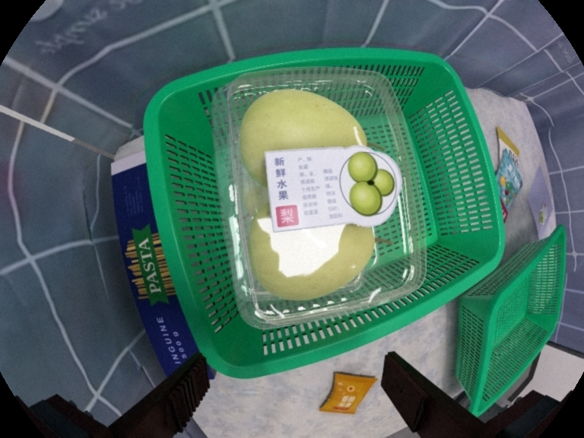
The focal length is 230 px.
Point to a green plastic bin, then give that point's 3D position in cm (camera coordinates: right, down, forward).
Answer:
[242, 359], at (-4.1, 11.6, 16.0)

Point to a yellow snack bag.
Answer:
[341,402]

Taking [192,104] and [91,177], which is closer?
[192,104]

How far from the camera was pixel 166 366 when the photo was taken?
215mm

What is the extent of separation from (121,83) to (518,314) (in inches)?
30.90

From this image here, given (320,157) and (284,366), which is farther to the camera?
(284,366)

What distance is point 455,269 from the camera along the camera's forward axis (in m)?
0.20

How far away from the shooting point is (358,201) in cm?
10.9

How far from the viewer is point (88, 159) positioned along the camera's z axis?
0.22m

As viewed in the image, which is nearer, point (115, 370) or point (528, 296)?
point (115, 370)

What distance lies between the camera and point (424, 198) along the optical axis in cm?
26.9

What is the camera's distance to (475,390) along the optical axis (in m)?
0.19

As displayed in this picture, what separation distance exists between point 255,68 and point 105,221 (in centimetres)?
30.3

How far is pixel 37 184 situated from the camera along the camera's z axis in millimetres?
130

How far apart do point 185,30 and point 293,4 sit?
91mm

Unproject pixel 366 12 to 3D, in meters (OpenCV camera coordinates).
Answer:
(0.071, -0.199, 0.146)

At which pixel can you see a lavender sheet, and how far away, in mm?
(541,196), 321 mm

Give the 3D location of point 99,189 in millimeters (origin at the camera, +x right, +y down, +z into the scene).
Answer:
(-295, -45, 257)

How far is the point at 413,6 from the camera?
0.423 feet

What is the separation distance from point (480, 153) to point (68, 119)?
0.43 m
